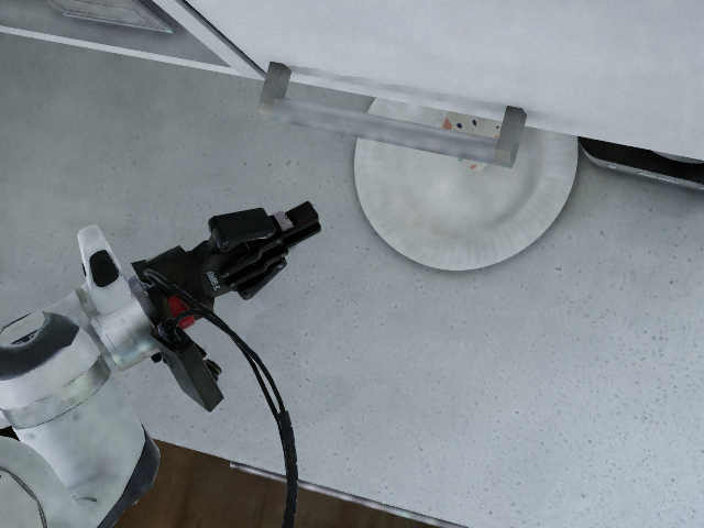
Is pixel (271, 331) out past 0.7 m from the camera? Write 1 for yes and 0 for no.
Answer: 1
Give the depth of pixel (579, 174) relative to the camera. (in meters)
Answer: In camera coordinates, pixel (579, 174) has a depth of 1.43 m.
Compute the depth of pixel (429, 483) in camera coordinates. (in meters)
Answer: From where the picture was taken, pixel (429, 483) is about 1.42 m away.
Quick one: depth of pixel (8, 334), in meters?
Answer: The image puts pixel (8, 334) at a depth of 1.26 m.
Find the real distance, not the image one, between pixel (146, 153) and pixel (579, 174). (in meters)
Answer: Pixel (579, 174) lies at a distance from pixel (146, 153) of about 0.46 m.
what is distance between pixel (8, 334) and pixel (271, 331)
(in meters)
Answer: A straight line from pixel (8, 334) to pixel (271, 331) would be 0.32 m long.
